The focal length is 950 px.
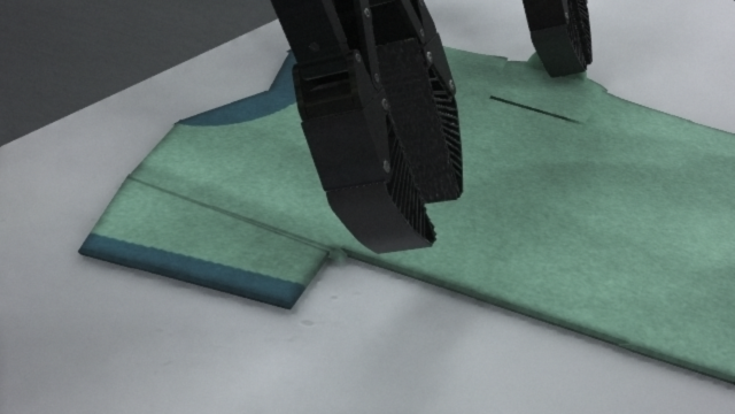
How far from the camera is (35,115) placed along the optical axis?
2213 mm

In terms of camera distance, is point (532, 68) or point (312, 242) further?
point (532, 68)

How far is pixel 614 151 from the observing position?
60.7 cm

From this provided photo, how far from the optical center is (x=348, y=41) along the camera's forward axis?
1.204 ft

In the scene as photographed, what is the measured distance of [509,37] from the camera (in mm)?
797

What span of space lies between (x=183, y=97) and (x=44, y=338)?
253mm

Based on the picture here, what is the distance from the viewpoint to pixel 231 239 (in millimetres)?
452

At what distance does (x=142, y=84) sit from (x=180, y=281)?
222mm

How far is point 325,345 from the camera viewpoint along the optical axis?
0.400 m

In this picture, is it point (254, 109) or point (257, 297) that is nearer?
point (257, 297)

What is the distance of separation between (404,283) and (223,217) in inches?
3.78

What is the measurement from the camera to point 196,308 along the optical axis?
41.0 centimetres

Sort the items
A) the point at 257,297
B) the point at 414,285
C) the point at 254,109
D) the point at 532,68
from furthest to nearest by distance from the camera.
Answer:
the point at 532,68 > the point at 254,109 > the point at 414,285 > the point at 257,297

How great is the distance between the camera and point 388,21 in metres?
0.409

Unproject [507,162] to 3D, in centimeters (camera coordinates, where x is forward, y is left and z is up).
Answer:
(57.0, -8.4, 2.7)

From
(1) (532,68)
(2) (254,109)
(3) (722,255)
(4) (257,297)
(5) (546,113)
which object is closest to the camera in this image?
(4) (257,297)

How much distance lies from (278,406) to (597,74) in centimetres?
47.6

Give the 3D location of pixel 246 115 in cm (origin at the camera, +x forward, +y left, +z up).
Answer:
(57.7, 7.4, 5.5)

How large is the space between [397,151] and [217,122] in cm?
21.1

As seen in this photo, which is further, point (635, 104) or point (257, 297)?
point (635, 104)

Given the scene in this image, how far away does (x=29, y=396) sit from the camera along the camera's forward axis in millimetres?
350

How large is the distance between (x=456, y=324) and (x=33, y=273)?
0.617ft

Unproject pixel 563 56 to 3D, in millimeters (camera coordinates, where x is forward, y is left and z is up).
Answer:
(673, -139, 106)
